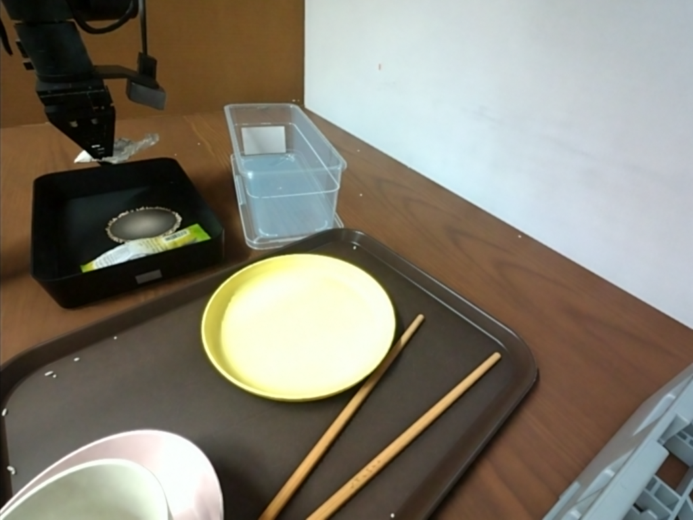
Q: What is the distance between the camera and the wooden chopstick at pixel [327, 509]?
A: approx. 221 mm
Q: Give me the depth of the yellow plate at pixel [303, 311].
A: approx. 363 mm
Q: is the crumpled white tissue at pixel [122, 149] further away than 1100 mm from cam
A: no
Q: So how far is the clear plastic bin at pixel [275, 152] from the wooden chopstick at pixel [327, 509]?
A: approx. 621 mm
Q: Nearer to camera: the surface at [63, 7], or the clear plastic bin at pixel [275, 152]?
A: the surface at [63, 7]
Q: What's the range from the camera to the surface at [249, 286]?
A: approx. 383 mm
